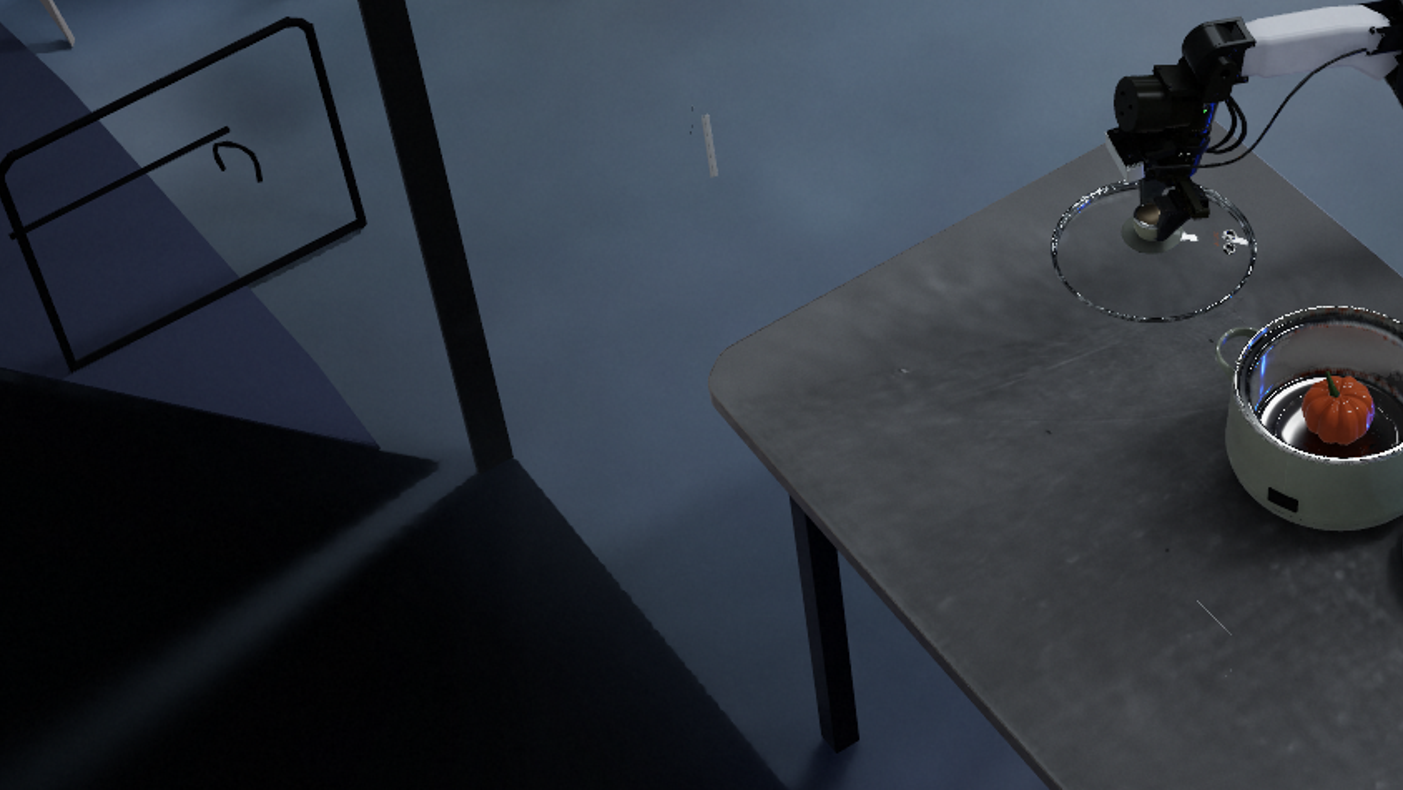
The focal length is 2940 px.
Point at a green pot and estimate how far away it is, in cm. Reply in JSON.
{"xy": [1285, 360], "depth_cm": 340.3}
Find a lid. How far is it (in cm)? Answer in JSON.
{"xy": [1201, 273], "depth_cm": 337.7}
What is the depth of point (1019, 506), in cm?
338.9
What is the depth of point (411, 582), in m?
4.33
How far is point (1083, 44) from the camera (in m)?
5.05
